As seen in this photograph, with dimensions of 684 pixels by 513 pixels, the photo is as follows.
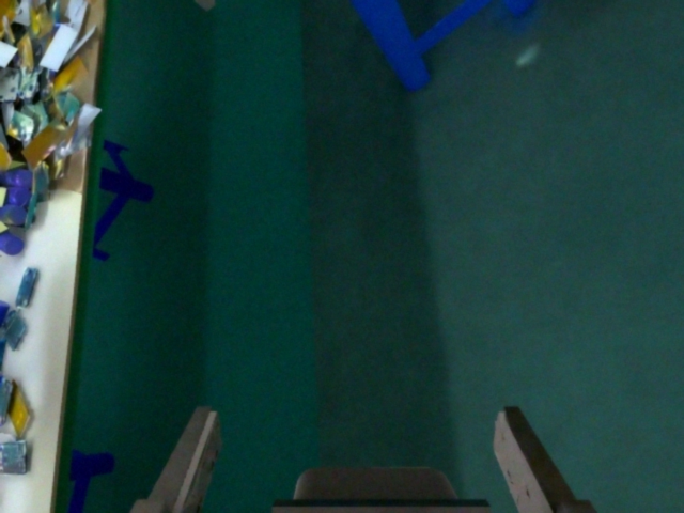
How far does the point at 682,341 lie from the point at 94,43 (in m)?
0.946

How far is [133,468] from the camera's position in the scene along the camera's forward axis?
147.0cm

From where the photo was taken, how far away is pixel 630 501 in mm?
818

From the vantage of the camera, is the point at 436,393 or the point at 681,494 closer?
the point at 681,494

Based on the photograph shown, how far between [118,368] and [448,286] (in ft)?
3.736

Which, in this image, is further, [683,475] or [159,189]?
[159,189]

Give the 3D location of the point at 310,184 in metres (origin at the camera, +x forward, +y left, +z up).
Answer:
(1.358, 0.086, 0.196)

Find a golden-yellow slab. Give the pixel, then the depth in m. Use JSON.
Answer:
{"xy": [17, 401], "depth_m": 0.408}

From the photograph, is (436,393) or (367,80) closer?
(436,393)

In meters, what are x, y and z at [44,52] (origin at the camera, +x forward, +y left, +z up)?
(0.515, 0.307, 0.210)

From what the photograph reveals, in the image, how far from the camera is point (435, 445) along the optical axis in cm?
101.0

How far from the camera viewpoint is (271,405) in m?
1.253

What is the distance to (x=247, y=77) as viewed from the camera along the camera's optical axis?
5.296 ft

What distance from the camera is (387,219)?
119.9 cm

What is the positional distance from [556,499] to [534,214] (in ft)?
3.164

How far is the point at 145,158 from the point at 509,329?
1428 mm

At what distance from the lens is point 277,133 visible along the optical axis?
147.7cm

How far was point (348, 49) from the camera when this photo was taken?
1.400 meters
